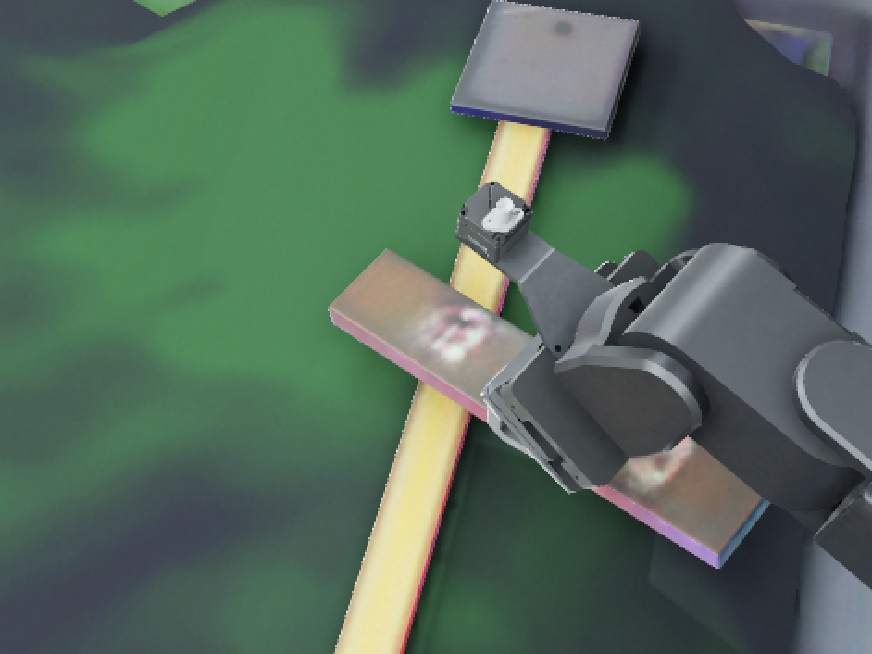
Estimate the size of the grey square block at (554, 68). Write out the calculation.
True size ~ 10.1 cm
Opposite edges: (470, 53), (625, 81)
Apparent size = sqrt((625 - 470)**2 + (81 - 53)**2) = 158 px
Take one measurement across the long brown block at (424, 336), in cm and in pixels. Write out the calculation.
True size ~ 5.3 cm
Opposite edges: (405, 368), (453, 289)
Apparent size = sqrt((453 - 405)**2 + (368 - 289)**2) = 92 px
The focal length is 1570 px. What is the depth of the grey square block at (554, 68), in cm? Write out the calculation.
Depth = focal length * true size / apparent size = 1570 * 10.1 / 158 = 100.4 cm
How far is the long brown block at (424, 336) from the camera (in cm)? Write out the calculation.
Depth = focal length * true size / apparent size = 1570 * 5.3 / 92 = 90.4 cm
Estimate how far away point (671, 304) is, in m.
0.645
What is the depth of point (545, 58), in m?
0.998
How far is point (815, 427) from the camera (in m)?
0.612
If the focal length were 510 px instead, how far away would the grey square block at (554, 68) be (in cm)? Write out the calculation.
Depth = focal length * true size / apparent size = 510 * 10.1 / 158 = 32.6 cm
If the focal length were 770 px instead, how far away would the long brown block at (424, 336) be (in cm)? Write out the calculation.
Depth = focal length * true size / apparent size = 770 * 5.3 / 92 = 44.4 cm
